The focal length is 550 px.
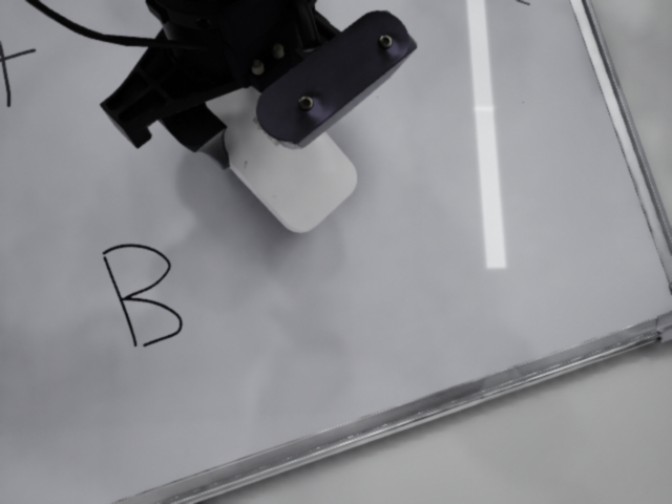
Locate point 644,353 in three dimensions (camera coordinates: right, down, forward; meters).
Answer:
(0.256, 0.084, 0.455)

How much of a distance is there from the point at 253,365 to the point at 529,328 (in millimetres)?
213

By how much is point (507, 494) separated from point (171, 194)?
0.337 meters

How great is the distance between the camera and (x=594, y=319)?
43.6 centimetres

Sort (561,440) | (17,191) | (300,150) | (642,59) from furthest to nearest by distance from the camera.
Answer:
(642,59)
(561,440)
(17,191)
(300,150)

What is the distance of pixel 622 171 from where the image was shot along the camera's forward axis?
0.460m

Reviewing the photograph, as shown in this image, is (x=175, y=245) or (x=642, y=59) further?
(x=642, y=59)

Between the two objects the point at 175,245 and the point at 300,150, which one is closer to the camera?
the point at 300,150

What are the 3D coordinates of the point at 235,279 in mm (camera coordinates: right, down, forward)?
(-72, 20, 391)

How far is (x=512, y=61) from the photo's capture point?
0.457 meters

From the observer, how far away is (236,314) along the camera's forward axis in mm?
388

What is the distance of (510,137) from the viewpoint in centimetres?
44.6

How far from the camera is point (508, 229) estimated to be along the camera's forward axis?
0.434 m

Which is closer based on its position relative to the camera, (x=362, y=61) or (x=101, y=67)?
(x=362, y=61)

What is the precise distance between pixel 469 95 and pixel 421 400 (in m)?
0.245

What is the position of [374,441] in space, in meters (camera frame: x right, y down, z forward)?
(0.028, 0.141, 0.406)

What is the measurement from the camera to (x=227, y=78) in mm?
269

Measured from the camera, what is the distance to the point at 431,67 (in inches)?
17.43

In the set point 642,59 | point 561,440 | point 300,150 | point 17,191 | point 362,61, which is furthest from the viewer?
point 642,59

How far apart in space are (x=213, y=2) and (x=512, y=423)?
0.364 metres

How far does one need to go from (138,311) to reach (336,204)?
15.6 centimetres

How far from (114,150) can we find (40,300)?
115mm

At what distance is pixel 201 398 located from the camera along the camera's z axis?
376 millimetres
